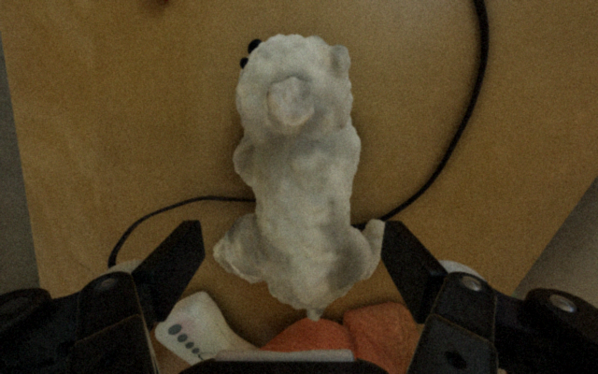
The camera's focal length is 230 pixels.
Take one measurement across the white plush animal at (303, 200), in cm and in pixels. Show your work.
Actual size ≈ 13.9 cm
Opposite edges: (289, 303), (326, 43)
Apparent size = √((326 - 289)² + (303 - 43)²) = 263 px
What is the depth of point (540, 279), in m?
0.24
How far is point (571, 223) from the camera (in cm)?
22.7
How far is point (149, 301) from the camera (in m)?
0.07
